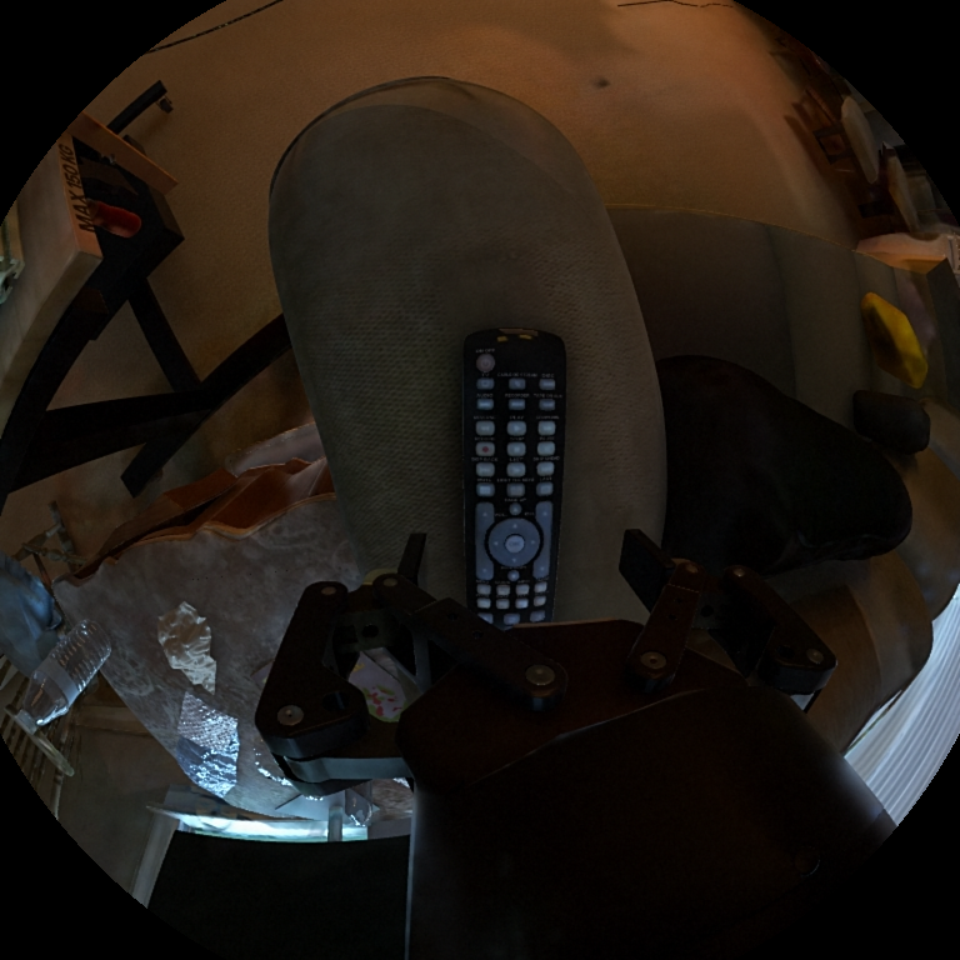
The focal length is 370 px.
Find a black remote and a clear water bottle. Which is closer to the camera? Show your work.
Black remote: at (516, 474), depth: about 17.2 cm
Clear water bottle: at (96, 643), depth: about 27.3 cm
Compare the depths: 17.2 < 27.3
Closer: black remote
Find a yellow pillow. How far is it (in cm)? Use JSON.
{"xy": [874, 324], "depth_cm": 53.1}
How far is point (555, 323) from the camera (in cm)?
18.8
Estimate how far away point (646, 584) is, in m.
0.132
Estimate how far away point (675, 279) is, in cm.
45.4
